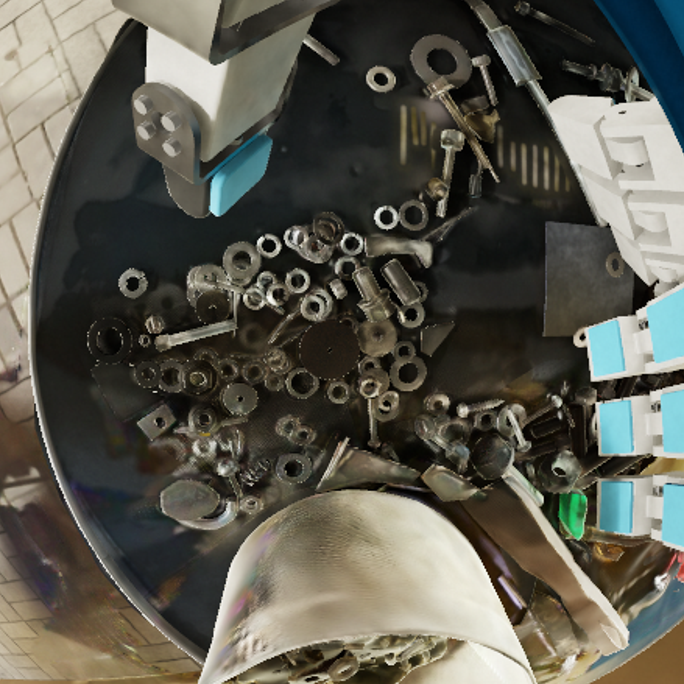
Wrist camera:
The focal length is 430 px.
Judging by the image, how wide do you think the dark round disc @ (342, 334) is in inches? Roughly 1.0 in
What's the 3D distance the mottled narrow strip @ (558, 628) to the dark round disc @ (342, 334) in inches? Roughly 9.6 in
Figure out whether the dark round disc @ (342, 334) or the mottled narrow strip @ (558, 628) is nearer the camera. The dark round disc
